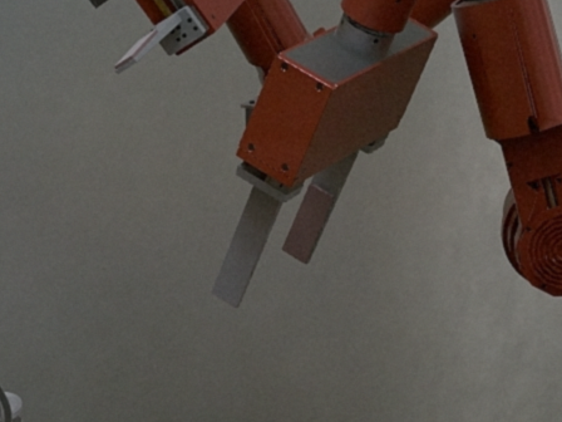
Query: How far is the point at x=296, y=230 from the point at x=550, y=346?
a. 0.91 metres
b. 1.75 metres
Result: b.
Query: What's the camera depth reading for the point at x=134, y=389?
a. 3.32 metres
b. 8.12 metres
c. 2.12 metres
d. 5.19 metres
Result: a.
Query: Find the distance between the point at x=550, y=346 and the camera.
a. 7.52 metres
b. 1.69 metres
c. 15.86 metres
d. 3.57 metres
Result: d.
